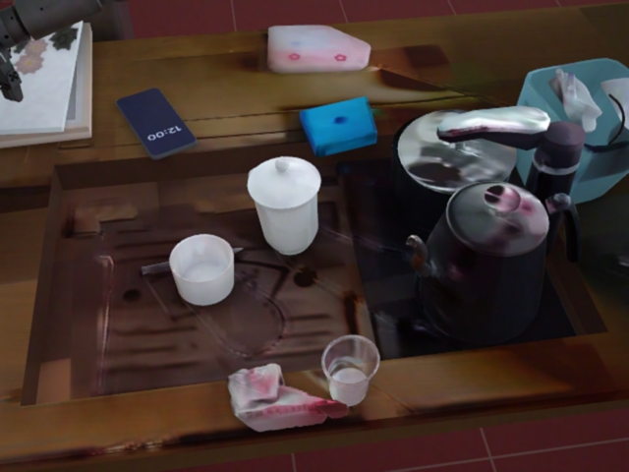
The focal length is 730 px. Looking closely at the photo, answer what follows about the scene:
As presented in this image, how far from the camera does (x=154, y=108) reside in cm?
109.4

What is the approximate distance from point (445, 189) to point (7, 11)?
55.8 centimetres

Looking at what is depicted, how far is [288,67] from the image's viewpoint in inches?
45.84

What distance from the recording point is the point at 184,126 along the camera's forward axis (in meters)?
1.066

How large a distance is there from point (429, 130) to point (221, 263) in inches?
12.83

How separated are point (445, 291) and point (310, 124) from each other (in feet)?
1.143

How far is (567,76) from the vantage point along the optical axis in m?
0.920

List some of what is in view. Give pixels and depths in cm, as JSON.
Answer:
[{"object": "white cup", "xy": [210, 255], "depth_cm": 94.8}, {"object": "blue sponge", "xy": [358, 119], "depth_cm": 105.8}, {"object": "black kettle", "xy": [498, 312], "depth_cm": 82.1}, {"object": "clear plastic cup", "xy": [343, 362], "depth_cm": 77.8}]

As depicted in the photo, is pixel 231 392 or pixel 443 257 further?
pixel 443 257

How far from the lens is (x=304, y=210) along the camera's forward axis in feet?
2.986

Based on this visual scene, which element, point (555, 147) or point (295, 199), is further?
point (295, 199)

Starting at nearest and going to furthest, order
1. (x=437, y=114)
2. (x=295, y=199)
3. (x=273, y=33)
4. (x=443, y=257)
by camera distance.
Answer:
(x=443, y=257), (x=295, y=199), (x=437, y=114), (x=273, y=33)

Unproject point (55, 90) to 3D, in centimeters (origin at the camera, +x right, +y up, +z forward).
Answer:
(-37.9, 21.2, 107.1)

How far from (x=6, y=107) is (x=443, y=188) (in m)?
0.630

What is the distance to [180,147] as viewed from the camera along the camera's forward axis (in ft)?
3.394

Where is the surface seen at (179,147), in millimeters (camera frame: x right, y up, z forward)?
(-191, 126, 1034)

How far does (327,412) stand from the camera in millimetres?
735

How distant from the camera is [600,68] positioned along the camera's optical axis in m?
1.019
